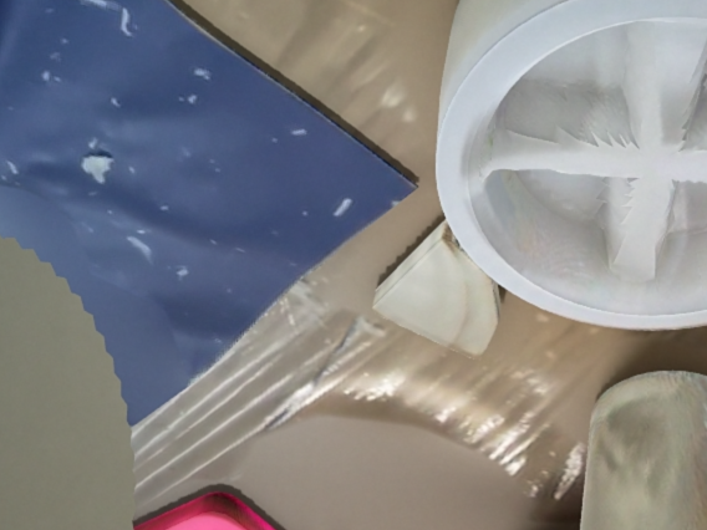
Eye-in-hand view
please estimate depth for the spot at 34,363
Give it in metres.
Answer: 0.182 metres
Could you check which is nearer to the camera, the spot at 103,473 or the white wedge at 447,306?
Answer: the spot at 103,473
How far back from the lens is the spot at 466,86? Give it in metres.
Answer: 0.215 metres
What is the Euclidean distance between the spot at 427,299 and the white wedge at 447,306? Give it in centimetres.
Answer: 0.6 centimetres
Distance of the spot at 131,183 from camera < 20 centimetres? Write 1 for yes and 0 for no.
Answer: 0
